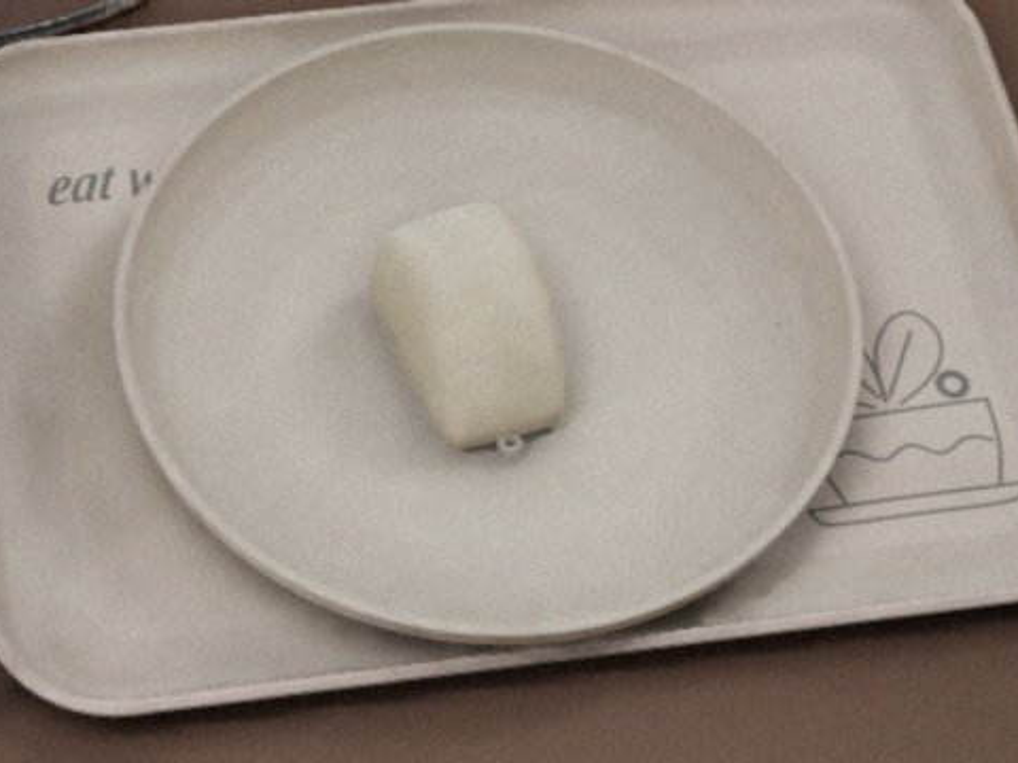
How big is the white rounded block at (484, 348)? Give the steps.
Actual size ≈ 6.3 cm
Opposite edges: (424, 217), (524, 434)
Size in pixels = √((524 - 424)² + (434 - 217)²) = 239 px
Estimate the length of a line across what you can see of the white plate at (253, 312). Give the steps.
Actual size ≈ 19.9 cm
Opposite edges: (114, 333), (863, 333)
Size in pixels = 863 - 114 = 749 px
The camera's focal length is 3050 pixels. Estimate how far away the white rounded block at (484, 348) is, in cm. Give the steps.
Depth = focal length · actual size / size in pixels = 3050 · 6.3 / 239 = 80.4 cm
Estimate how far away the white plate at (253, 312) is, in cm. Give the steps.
Depth = focal length · actual size / size in pixels = 3050 · 19.9 / 749 = 81.0 cm
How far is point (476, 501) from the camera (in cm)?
80.2
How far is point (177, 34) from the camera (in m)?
0.880
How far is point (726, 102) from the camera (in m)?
0.849
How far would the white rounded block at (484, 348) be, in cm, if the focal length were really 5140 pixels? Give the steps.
Depth = focal length · actual size / size in pixels = 5140 · 6.3 / 239 = 135.5 cm
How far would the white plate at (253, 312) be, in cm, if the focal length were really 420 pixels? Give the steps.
Depth = focal length · actual size / size in pixels = 420 · 19.9 / 749 = 11.2 cm
